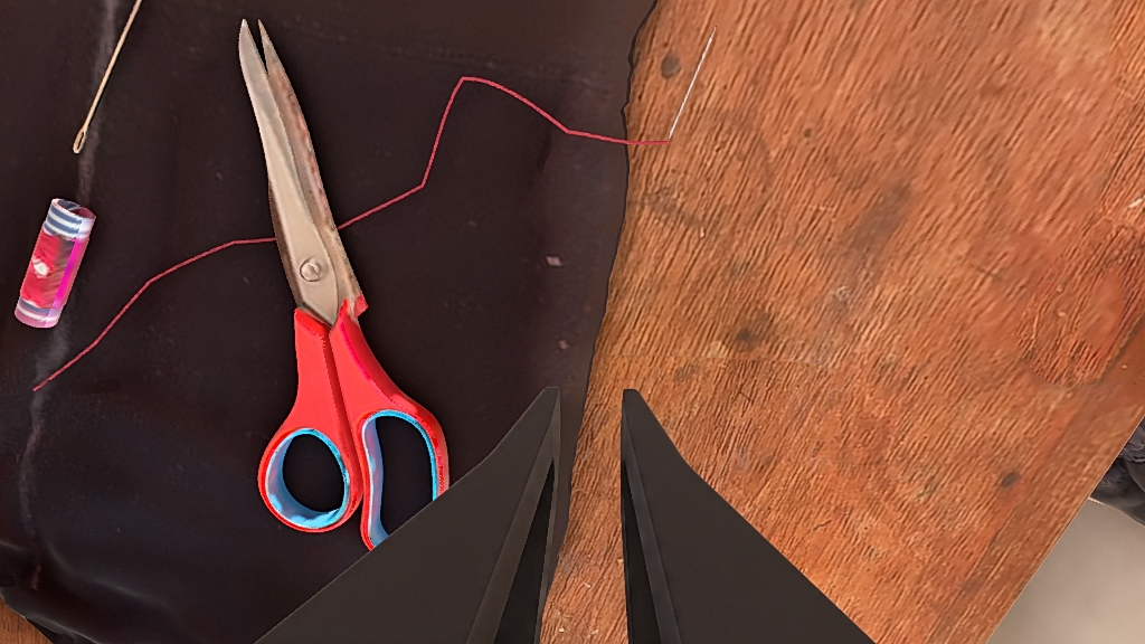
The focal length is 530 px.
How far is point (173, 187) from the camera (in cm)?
19.6
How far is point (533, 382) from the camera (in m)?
0.21
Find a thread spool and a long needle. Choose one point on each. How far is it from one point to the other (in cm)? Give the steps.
Thread spool: pixel (65, 226), depth ≈ 18.9 cm
Long needle: pixel (135, 12), depth ≈ 17.6 cm
Offset in the image plane ≈ 7.7 cm
Depth offset = 18.9 - 17.6 = 1.3 cm
Total distance = √(offset in the image plane² + depth offset²) = √(7.7² + 1.3²) = 7.8 cm
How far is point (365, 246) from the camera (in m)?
0.20
